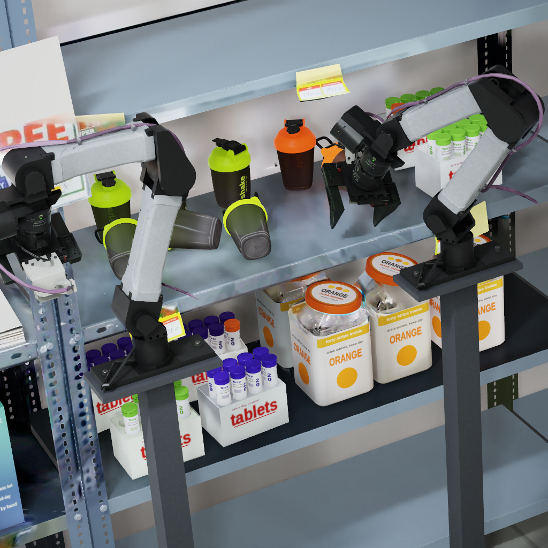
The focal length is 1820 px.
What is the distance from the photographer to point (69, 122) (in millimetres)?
3136

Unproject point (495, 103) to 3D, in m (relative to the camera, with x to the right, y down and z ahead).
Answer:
(0.383, -0.295, 3.148)

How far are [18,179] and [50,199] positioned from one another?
8.0 centimetres

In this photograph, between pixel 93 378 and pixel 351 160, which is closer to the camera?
pixel 93 378

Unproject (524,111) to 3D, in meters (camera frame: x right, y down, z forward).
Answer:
(0.435, -0.282, 3.154)

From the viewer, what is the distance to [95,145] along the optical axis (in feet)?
9.656

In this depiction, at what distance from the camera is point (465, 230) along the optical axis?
11.030 ft

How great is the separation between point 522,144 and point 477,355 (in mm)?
466

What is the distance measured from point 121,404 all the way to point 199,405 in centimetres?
16.8

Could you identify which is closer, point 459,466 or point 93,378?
point 93,378

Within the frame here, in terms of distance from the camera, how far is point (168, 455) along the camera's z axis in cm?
325.1

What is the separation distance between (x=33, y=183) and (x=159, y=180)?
22.3 centimetres

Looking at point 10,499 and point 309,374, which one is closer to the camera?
point 10,499

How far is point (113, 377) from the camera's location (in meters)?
3.119

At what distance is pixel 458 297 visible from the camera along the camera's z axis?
3.400 metres

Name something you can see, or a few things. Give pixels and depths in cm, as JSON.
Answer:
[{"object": "green lid shaker bottle", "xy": [252, 229], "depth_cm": 348.2}, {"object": "white jar", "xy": [326, 345], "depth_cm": 366.9}]

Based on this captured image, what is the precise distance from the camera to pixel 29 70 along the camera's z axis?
10.042ft

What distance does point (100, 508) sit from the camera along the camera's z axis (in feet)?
11.513
